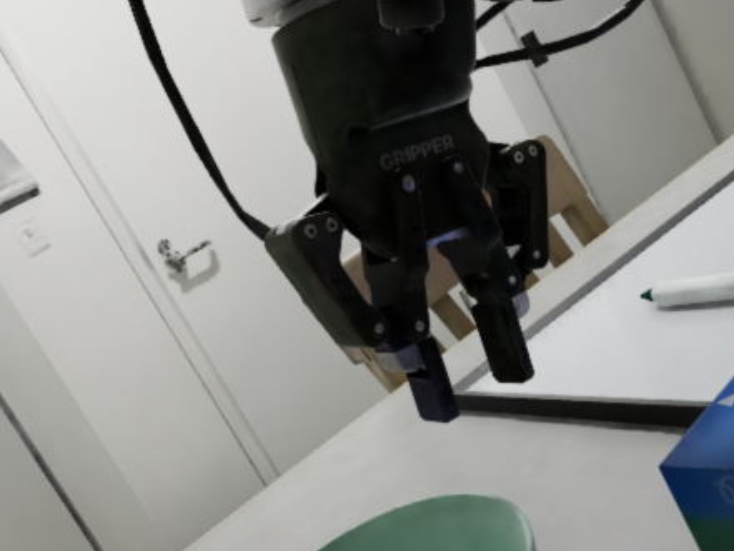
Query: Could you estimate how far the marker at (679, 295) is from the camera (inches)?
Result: 24.4 inches, roughly.
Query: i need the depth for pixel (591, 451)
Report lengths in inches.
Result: 20.6 inches or so.
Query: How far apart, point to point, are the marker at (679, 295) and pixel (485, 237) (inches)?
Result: My estimate is 12.4 inches.
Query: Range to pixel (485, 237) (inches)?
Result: Its depth is about 14.2 inches.
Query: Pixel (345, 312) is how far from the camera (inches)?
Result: 12.9 inches.
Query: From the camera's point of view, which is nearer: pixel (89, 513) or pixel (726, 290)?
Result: Going with pixel (726, 290).
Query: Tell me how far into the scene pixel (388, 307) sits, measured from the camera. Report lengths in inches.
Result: About 14.4 inches from the camera.
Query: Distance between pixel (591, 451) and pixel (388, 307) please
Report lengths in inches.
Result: They're about 8.9 inches apart.
